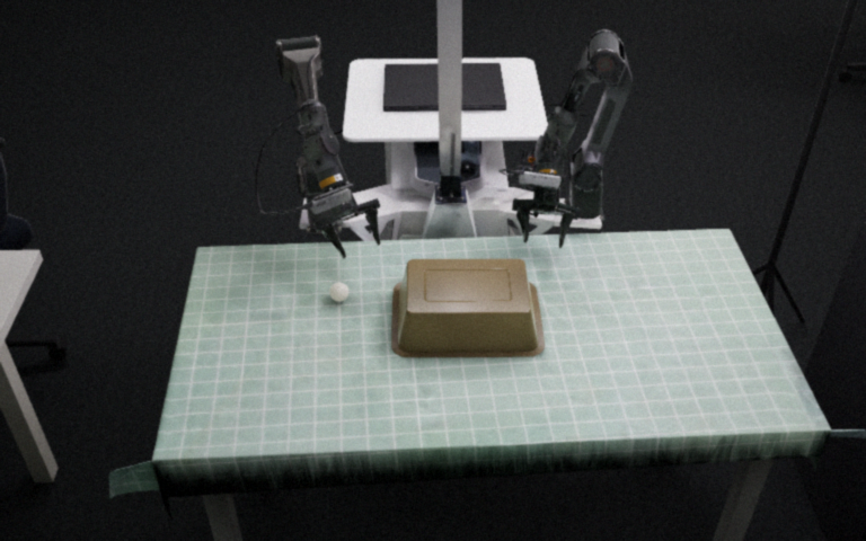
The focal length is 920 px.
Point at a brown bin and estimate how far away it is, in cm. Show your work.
Position in the image: (452, 310)
Edge pixels: (392, 308), (540, 308)
Apparent span = 540 − 392 = 148 px
Real span ≈ 30.8 cm
Distance = focal length × real span ÷ apparent span = 920 × 30.8 ÷ 148 = 191.5 cm
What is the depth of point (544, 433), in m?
1.67
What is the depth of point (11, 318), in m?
1.93
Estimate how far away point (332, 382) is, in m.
1.76
